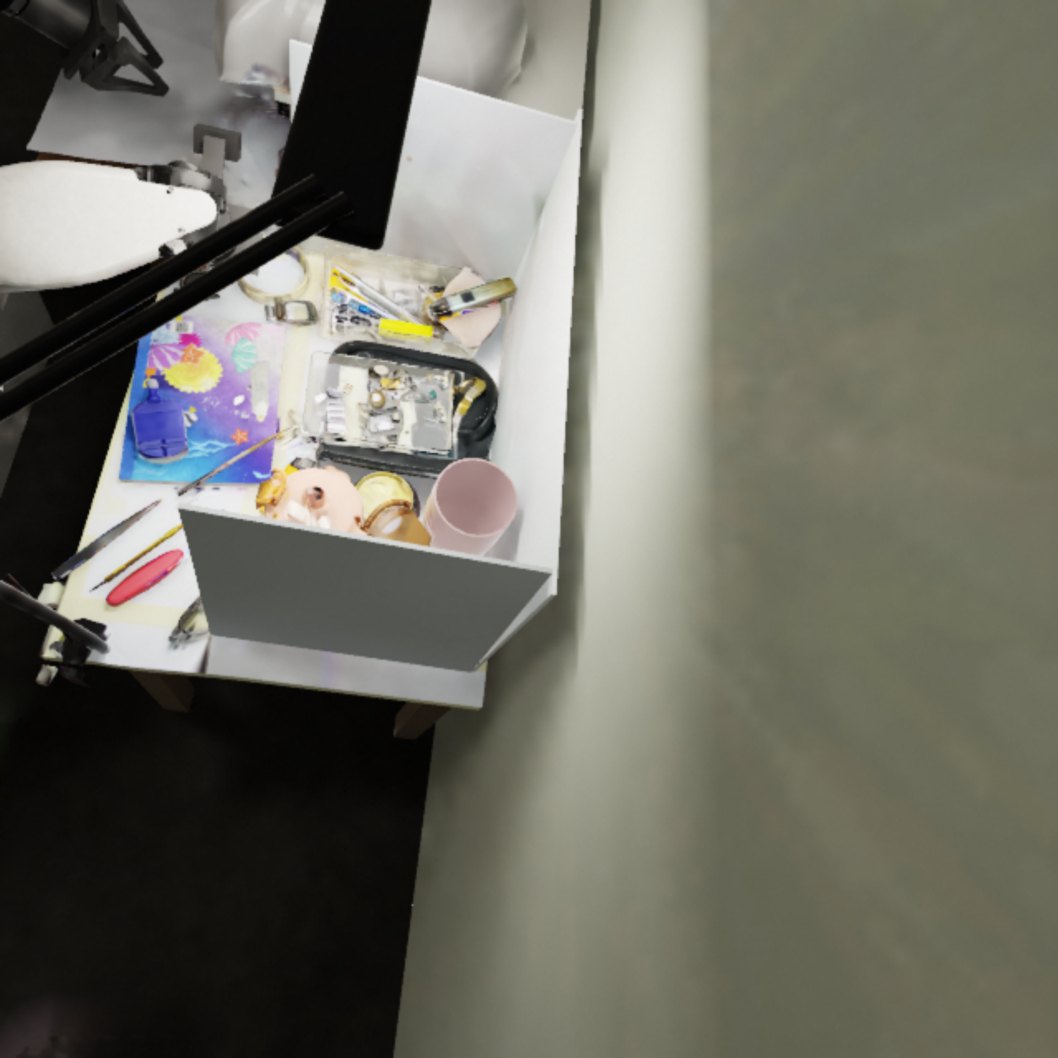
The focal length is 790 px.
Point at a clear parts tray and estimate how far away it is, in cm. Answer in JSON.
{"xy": [410, 433], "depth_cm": 93.0}
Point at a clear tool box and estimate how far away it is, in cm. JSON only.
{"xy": [412, 271], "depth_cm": 101.1}
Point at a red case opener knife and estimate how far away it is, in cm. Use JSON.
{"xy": [161, 567], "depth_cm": 80.4}
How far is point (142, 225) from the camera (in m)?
0.645
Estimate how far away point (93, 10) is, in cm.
83.6
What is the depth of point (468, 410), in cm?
97.1
